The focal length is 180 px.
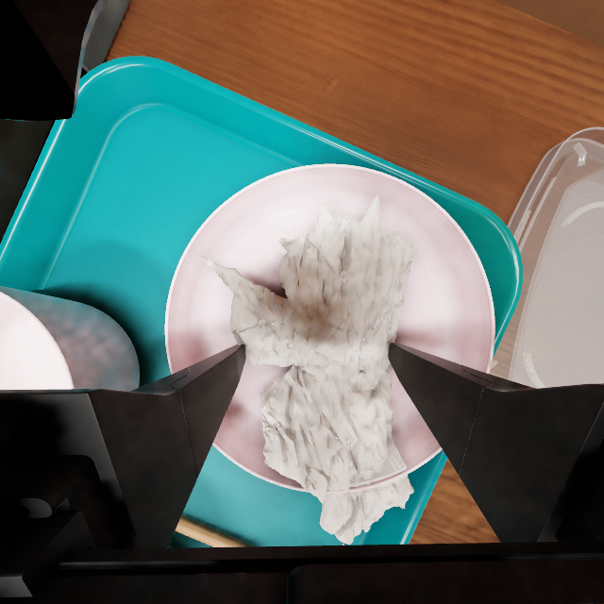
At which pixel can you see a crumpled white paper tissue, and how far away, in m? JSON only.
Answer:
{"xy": [331, 376], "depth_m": 0.111}

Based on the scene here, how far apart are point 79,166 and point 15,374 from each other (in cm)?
14.5

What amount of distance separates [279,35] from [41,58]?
0.215 m

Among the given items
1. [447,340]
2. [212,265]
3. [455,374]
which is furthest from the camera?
[447,340]

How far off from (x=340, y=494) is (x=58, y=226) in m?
0.243

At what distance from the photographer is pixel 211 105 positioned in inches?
4.59

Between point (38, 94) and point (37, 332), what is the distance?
203 mm

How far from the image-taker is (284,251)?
12.3 centimetres

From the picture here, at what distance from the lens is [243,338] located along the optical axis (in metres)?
0.098

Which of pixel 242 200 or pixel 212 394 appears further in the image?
pixel 242 200

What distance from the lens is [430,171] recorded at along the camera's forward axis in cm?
13.2

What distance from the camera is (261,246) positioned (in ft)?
0.402

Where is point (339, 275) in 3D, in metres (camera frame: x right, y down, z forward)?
(0.019, -0.014, 0.094)

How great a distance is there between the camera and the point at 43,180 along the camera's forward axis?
4.44 inches

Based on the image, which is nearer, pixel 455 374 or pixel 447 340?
pixel 455 374

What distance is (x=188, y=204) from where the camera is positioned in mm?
126

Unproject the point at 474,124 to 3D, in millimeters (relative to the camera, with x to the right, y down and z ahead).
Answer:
(123, -127, 132)

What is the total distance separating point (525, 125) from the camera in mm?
132
